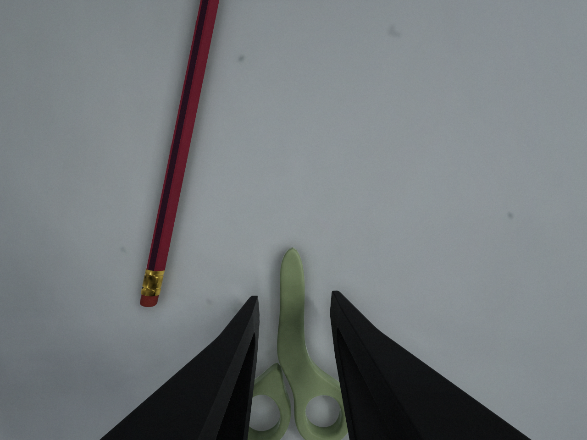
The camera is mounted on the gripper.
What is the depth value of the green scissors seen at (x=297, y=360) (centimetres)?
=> 11.4 cm
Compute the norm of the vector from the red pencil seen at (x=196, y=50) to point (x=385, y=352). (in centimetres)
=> 13.6 cm
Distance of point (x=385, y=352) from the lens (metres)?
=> 0.063 m
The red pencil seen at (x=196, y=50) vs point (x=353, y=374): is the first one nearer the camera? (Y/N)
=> N
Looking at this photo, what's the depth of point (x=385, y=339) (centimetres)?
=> 6.9 cm
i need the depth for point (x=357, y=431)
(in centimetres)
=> 7.8 cm
